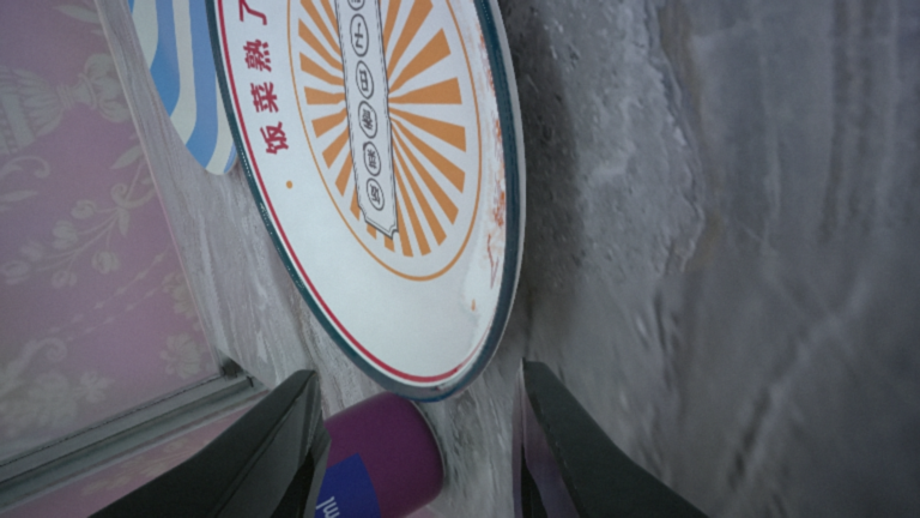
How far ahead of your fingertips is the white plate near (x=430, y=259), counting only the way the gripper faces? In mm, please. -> About 111 mm, forward only.
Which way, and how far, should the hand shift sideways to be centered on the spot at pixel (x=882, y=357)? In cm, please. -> Roughly 8.1 cm to the right for the spot at pixel (x=882, y=357).
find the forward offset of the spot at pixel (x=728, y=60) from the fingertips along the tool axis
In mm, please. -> About 39 mm.
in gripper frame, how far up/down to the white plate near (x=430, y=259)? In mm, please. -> The up/down move of the end effector in its own frame that lines it up with the white plate near (x=430, y=259) is 36 mm down.
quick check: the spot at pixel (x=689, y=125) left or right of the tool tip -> Right.
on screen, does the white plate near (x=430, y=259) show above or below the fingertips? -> The white plate near (x=430, y=259) appears above the fingertips in the photo.
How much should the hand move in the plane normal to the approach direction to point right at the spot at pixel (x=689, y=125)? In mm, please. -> Aligning the claw with the spot at pixel (x=689, y=125) in the gripper's own frame takes 53 mm to the right and 33 mm up.
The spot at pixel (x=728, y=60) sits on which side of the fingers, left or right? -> Looks like right.
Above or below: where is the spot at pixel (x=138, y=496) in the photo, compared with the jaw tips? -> In the photo, the spot at pixel (x=138, y=496) is below the jaw tips.
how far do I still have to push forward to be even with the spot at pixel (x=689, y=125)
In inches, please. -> Still 1.7 in.
